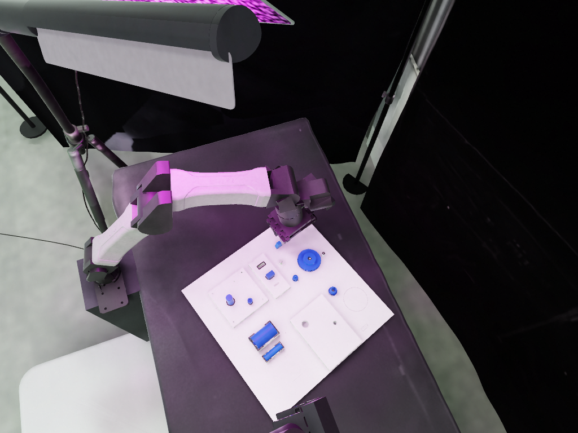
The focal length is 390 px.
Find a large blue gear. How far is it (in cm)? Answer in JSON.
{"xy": [307, 265], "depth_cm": 102.2}
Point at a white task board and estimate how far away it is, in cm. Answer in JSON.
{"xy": [333, 328], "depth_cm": 94.9}
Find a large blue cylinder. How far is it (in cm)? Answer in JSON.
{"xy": [261, 335], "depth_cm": 91.8}
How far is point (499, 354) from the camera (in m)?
1.446
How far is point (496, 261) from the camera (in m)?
1.265
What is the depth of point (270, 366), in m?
0.919
